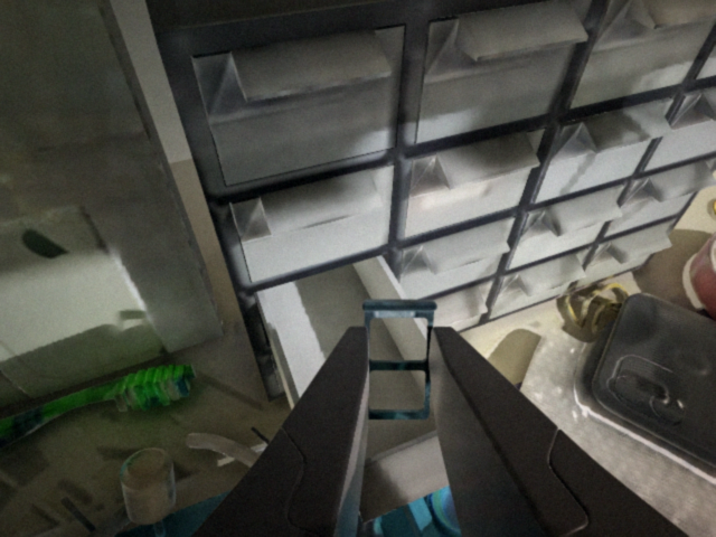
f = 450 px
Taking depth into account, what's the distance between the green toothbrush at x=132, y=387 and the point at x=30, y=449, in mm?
47

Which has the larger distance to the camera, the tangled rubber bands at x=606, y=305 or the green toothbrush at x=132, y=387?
tangled rubber bands

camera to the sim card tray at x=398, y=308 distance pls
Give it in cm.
9.6

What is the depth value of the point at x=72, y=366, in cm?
19.0

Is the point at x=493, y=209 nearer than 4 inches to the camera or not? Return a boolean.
False

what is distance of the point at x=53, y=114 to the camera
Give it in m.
0.123

